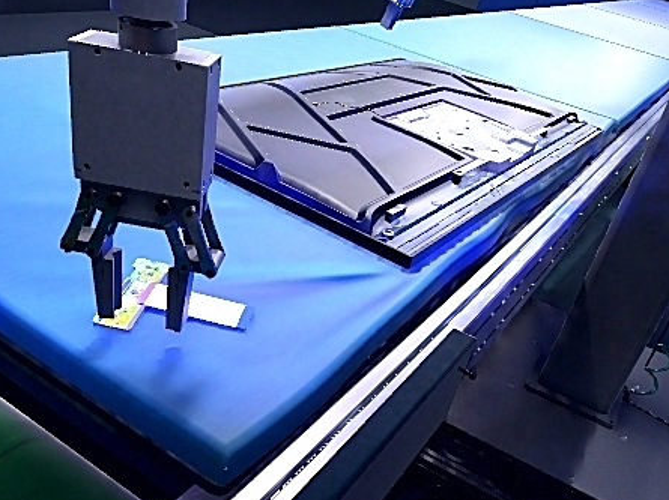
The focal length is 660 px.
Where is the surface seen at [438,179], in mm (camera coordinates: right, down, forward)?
(145, -96, 925)

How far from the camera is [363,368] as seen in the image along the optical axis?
2.077 feet

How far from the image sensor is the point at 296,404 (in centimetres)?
52.1

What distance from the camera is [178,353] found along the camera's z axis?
0.544 meters

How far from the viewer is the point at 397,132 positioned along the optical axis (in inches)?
41.81

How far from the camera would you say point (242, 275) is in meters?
0.671

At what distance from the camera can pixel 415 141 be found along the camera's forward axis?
1042 millimetres

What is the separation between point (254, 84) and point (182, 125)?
30.77 inches

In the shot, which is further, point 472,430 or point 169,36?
point 472,430

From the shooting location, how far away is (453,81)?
4.778 ft

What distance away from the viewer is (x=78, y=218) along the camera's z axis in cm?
49.0

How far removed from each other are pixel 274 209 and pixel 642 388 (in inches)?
36.57

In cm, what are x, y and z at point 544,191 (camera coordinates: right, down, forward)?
(35.1, -9.6, 110.4)

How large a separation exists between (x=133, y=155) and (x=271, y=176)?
374 millimetres

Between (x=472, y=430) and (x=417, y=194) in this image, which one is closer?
(x=417, y=194)

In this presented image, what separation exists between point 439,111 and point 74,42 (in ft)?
2.869

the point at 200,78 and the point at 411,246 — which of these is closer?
the point at 200,78

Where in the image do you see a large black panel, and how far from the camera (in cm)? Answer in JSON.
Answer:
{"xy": [423, 188], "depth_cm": 88.9}
